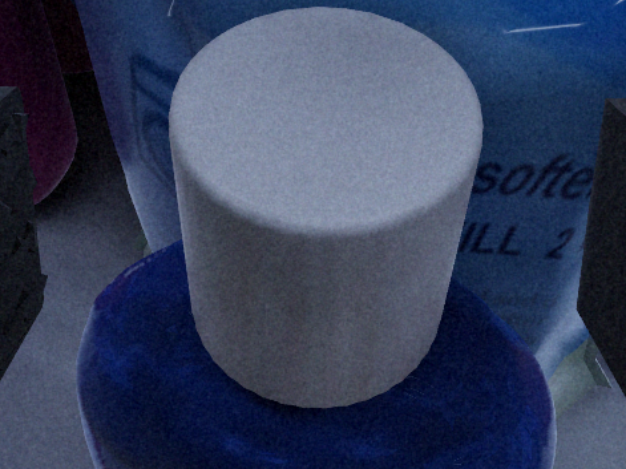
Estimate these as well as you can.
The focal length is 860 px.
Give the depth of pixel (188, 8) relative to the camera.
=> 0.135 metres
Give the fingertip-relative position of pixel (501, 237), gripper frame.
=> right 0.032 metres / down 0.028 metres / forward 0.049 metres
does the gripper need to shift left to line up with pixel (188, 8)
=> yes
